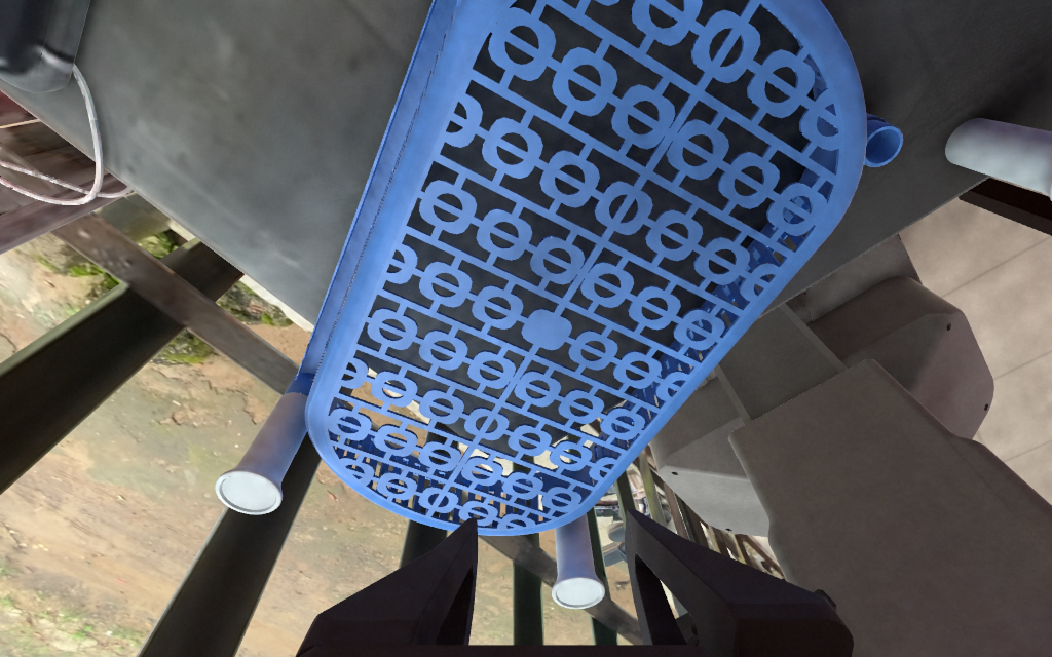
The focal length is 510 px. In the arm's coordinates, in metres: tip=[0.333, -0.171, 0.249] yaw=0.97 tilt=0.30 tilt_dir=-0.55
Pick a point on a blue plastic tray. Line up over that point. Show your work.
Blue plastic tray: pixel (350, 294)
Going straight down, the gripper lands at: (535, 305)
Gap right in the image ≈ -0.085 m
Gap up in the image ≈ 0.036 m
Image right, in the arm's axes = (cos(yaw), sin(yaw)) = (cos(0.97), sin(0.97)) = (0.565, 0.825)
Image up, in the arm's axes = (-sin(yaw), cos(yaw)) = (-0.825, 0.565)
Move = gap right × image right + gap up × image up = -0.085 × (0.565, 0.825) + 0.036 × (-0.825, 0.565) = (-0.078, -0.050) m
Target = tip + move = (0.333, -0.171) + (-0.078, -0.050) = (0.255, -0.221) m
Distance to move = √((-0.078)² + (-0.050)²) = 0.093 m
Lined up to begin with (within 0.02 m)? 0.093 ≥ 0.02, so no
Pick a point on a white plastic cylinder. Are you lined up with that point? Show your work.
White plastic cylinder: pixel (1034, 165)
Going straight down, the gripper lands at: (535, 305)
Gap right in the image ≈ 0.202 m
Gap up in the image ≈ 0.089 m
Image right, in the arm's axes = (cos(yaw), sin(yaw)) = (cos(0.97), sin(0.97)) = (0.565, 0.825)
Image up, in the arm's axes = (-sin(yaw), cos(yaw)) = (-0.825, 0.565)
Move = gap right × image right + gap up × image up = 0.202 × (0.565, 0.825) + 0.089 × (-0.825, 0.565) = (0.041, 0.217) m
Target = tip + move = (0.333, -0.171) + (0.041, 0.217) = (0.374, 0.046) m
Distance to move = √(0.041² + 0.217²) = 0.221 m
Lined up (within 0.02 m)? 0.221 ≥ 0.02, so no
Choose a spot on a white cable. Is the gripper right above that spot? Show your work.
White cable: pixel (88, 105)
Going straight down, the gripper lands at: (535, 305)
Gap right in the image ≈ -0.207 m
Gap up in the image ≈ 0.108 m
Image right, in the arm's axes = (cos(yaw), sin(yaw)) = (cos(0.97), sin(0.97)) = (0.565, 0.825)
Image up, in the arm's axes = (-sin(yaw), cos(yaw)) = (-0.825, 0.565)
Move = gap right × image right + gap up × image up = -0.207 × (0.565, 0.825) + 0.108 × (-0.825, 0.565) = (-0.206, -0.110) m
Target = tip + move = (0.333, -0.171) + (-0.206, -0.110) = (0.127, -0.281) m
Distance to move = √((-0.206)² + (-0.110)²) = 0.234 m
Lined up (within 0.02 m)? 0.234 ≥ 0.02, so no
